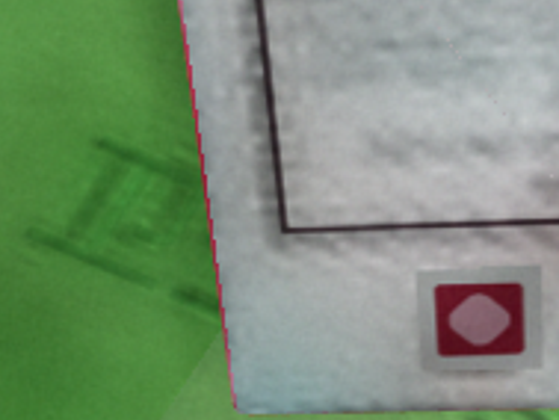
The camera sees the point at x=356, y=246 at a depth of 21 centimetres.
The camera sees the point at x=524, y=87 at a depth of 20 centimetres.
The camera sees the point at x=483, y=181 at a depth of 21 centimetres.
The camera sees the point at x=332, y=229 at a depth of 21 centimetres.
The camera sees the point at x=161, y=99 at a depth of 25 centimetres.
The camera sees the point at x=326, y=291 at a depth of 22 centimetres.
